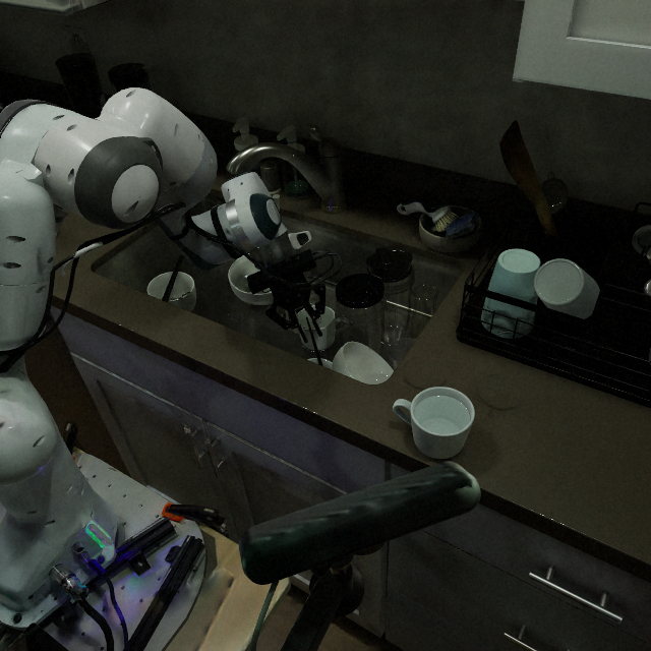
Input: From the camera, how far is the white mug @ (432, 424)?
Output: 838 millimetres.
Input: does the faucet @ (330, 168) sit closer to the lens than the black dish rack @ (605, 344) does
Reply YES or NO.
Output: NO.
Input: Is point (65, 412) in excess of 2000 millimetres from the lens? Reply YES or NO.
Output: NO.
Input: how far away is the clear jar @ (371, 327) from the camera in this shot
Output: 1148 millimetres.
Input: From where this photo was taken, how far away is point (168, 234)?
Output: 952 millimetres.
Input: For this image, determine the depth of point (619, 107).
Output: 1035 millimetres.
